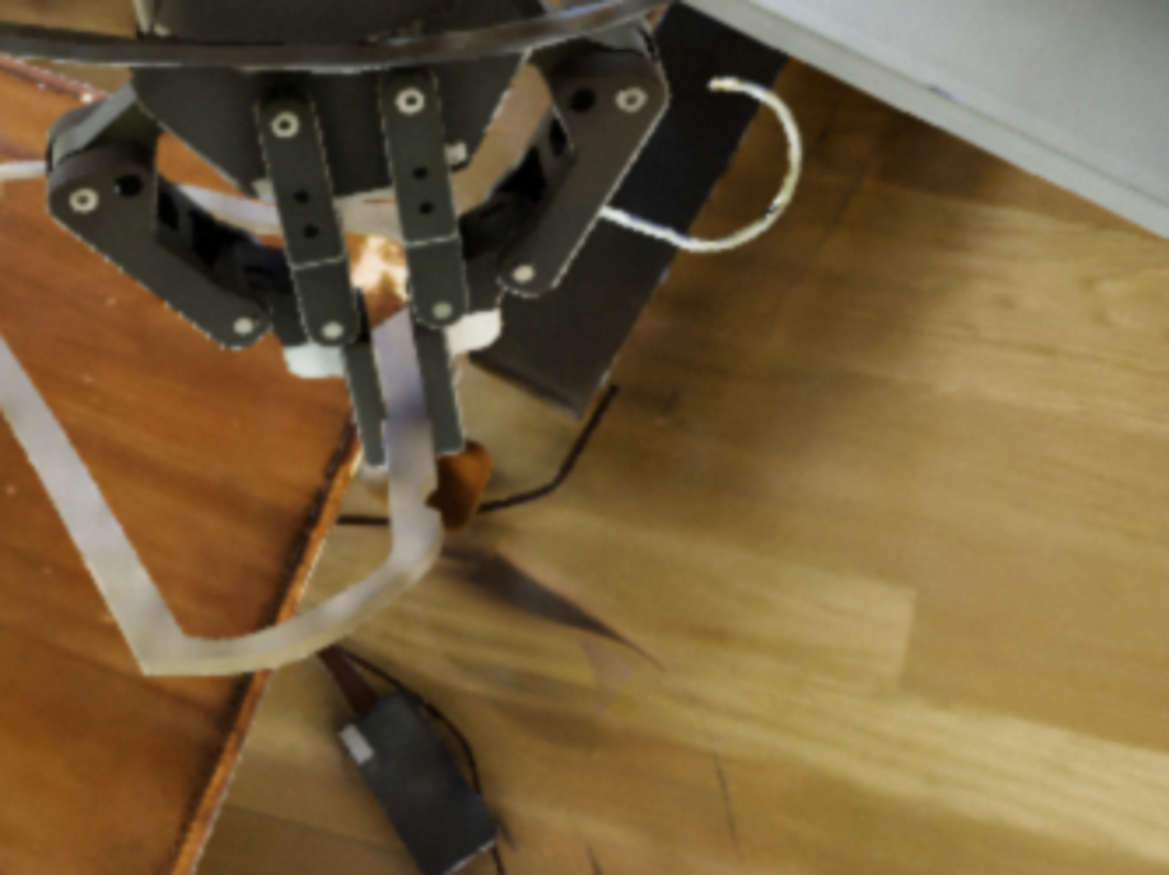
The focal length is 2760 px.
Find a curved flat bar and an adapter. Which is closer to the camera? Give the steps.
Curved flat bar: at (103, 547), depth ~ 56.8 cm
Adapter: at (386, 747), depth ~ 151.7 cm
Compare the depths: 56.8 < 151.7
Answer: curved flat bar
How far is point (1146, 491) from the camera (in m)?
1.52
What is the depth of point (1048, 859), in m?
1.49
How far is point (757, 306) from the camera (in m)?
1.57
